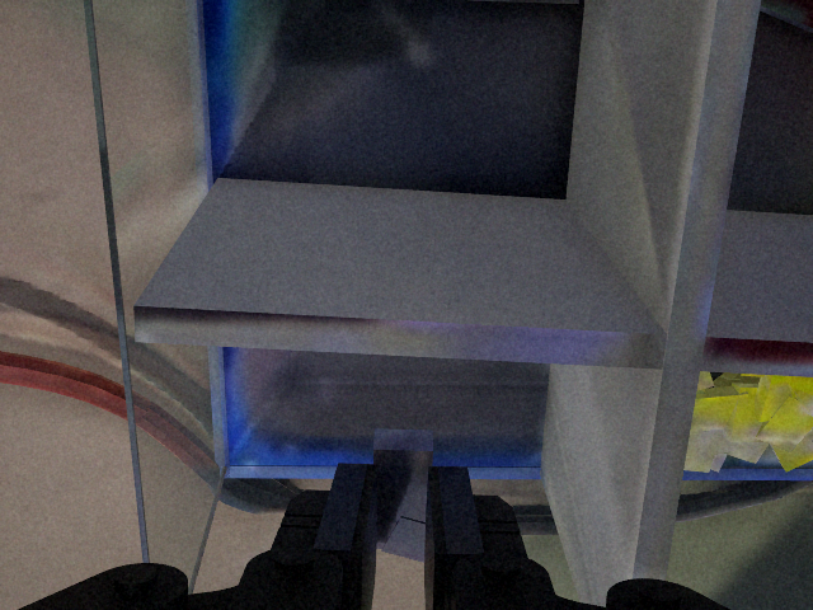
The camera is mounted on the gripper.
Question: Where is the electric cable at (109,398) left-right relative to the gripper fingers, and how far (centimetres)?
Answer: Maybe 8.0 centimetres left.

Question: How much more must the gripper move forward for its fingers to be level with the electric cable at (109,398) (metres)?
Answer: 0.093 metres in the pointing direction.

